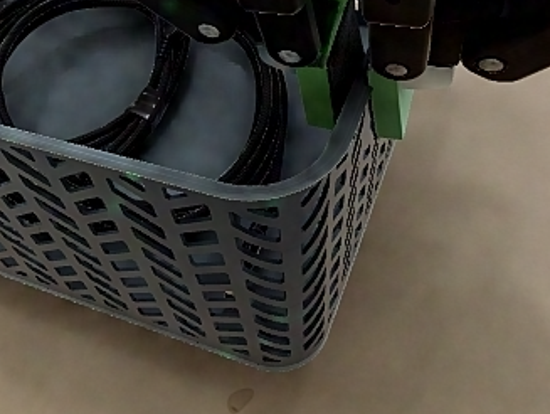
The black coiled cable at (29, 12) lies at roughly 322 mm from the camera.
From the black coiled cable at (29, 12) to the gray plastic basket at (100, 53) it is 53 mm.
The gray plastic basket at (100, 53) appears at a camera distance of 367 mm.
